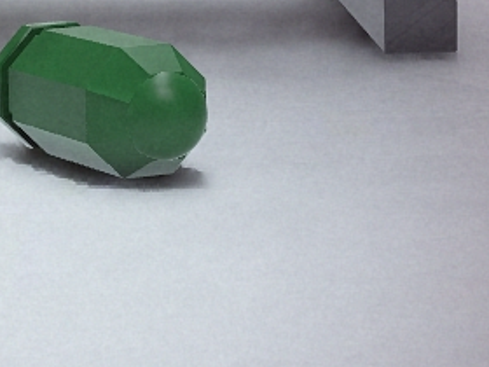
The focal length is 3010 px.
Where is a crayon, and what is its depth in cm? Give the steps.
Location: (130, 116)
Edges: (83, 163), (113, 31)
Span in pixels = √((113 - 83)² + (163 - 31)²) = 135 px
Actual span ≈ 1.8 cm
Depth = focal length × actual span / span in pixels = 3010 × 1.8 / 135 = 40.1 cm
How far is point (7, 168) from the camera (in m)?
0.402
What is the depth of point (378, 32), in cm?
50.6
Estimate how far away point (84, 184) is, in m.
0.388
